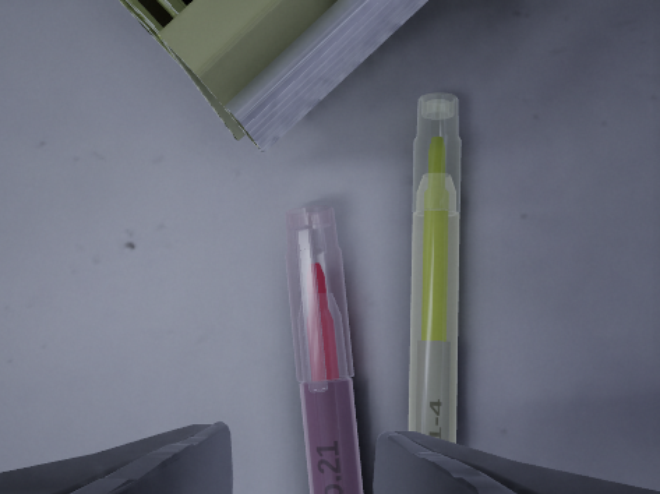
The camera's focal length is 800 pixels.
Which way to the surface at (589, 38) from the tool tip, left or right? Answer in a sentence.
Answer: With the gripper as reference, the surface at (589, 38) sits to the right.
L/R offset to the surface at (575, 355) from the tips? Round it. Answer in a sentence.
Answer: Centering the tool tip on the surface at (575, 355) calls for a sideways translation of 6 cm to the right.
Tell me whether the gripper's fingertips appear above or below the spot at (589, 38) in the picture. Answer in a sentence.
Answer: In the picture, the gripper's fingertips are below the spot at (589, 38).
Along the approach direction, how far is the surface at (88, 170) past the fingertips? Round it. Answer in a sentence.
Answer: For the fingertips to be even with the surface at (88, 170), the arm must advance 10 cm.
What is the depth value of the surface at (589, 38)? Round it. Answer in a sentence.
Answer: Judging by eye, the surface at (589, 38) is 19 cm from the camera.
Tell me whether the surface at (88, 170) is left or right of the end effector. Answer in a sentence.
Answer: With the gripper as reference, the surface at (88, 170) sits to the left.
